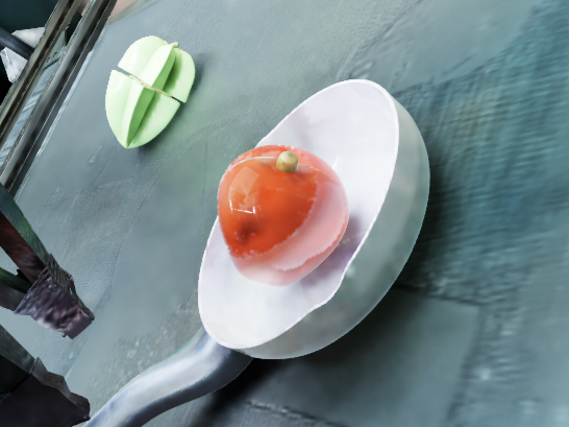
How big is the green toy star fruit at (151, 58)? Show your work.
Real span ≈ 4.6 cm
Endpoints: (129, 47), (194, 79)
Apparent span = sqrt((194 - 129)^2 + (79 - 47)^2) = 72 px
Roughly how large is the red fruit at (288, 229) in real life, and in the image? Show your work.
Real span ≈ 5.0 cm
Endpoints: (229, 170), (321, 262)
Apparent span = sqrt((321 - 229)^2 + (262 - 170)^2) = 130 px
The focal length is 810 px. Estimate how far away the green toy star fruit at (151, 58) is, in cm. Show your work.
Distance from the camera = focal length * real span / apparent span = 810 * 4.6 / 72 = 51.7 cm
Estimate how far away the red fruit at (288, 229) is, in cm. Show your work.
Distance from the camera = focal length * real span / apparent span = 810 * 5.0 / 130 = 31.2 cm
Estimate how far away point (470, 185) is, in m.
0.292
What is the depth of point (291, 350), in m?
0.286
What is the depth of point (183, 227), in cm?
45.7
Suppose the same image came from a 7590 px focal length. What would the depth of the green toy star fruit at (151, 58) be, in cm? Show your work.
Distance from the camera = focal length * real span / apparent span = 7590 * 4.6 / 72 = 484.9 cm
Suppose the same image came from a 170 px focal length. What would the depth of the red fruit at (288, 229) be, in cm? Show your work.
Distance from the camera = focal length * real span / apparent span = 170 * 5.0 / 130 = 6.5 cm
